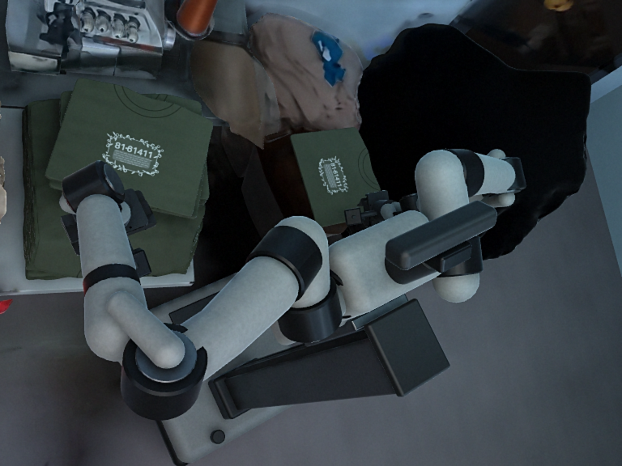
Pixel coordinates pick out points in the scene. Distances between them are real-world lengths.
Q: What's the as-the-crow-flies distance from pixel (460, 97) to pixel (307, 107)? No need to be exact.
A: about 0.5 meters
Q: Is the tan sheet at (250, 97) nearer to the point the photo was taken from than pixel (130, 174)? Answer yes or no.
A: no
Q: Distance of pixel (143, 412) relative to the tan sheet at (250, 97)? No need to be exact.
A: about 1.1 meters
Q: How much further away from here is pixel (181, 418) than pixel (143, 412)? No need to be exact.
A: about 1.1 meters
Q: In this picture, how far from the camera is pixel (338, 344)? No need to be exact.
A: about 1.1 meters
